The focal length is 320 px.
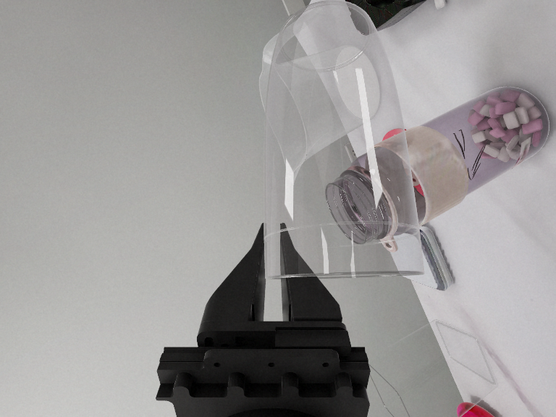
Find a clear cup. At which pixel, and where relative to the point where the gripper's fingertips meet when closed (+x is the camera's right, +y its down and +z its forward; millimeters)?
(354, 218), offset (36, -9, -61)

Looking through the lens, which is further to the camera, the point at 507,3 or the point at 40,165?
the point at 40,165

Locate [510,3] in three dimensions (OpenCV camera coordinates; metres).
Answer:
(0.200, -0.175, 0.275)

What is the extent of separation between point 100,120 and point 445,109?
3.789ft

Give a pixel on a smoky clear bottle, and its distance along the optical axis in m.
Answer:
(455, 145), 0.262 m

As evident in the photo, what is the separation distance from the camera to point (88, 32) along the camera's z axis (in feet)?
3.726

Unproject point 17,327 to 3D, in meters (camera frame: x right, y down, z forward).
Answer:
(-0.905, 0.413, 1.113)

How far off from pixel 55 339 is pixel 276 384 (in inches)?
53.21

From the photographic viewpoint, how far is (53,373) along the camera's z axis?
45.09 inches

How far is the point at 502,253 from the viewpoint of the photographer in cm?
41.0

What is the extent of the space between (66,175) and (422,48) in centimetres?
119.2

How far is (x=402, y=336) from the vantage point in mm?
1494

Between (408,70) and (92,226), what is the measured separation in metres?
1.150

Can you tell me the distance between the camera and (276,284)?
52.59 inches

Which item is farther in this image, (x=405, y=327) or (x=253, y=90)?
(x=405, y=327)

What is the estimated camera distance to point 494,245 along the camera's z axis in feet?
1.364

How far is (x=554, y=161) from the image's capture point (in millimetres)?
302

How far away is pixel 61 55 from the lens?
111.8cm

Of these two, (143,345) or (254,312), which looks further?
(143,345)

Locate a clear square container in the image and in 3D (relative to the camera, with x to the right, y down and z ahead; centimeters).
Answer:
[428,368], at (24.3, 25.9, 51.7)
